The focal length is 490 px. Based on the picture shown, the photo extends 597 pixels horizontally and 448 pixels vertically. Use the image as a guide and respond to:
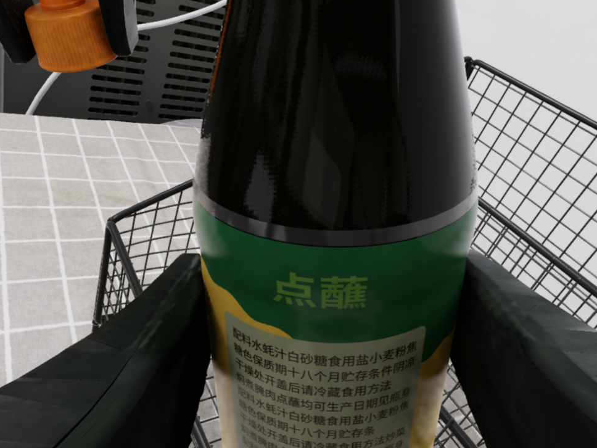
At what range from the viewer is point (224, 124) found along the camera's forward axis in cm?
7.8

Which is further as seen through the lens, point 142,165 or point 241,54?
point 142,165

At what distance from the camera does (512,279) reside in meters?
0.094

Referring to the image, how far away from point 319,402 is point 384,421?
1.5 cm

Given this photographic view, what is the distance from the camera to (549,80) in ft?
1.511

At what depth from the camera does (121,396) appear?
0.200 ft

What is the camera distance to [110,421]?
0.183ft

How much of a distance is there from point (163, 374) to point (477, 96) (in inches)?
20.47

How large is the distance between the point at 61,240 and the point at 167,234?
0.091m

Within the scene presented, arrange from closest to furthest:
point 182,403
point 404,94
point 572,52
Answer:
point 404,94, point 182,403, point 572,52

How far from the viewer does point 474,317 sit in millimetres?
94

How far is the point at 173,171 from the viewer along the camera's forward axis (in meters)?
0.562

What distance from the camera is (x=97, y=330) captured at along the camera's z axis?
0.081 m

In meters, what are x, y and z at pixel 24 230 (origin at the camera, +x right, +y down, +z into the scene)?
(-0.226, 0.005, 0.405)

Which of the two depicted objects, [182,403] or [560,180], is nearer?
[182,403]

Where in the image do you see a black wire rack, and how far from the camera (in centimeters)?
[547,252], 22.0 centimeters

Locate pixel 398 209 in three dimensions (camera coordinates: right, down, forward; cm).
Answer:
(1.5, -0.2, 7.4)

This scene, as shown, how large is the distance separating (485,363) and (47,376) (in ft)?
0.236
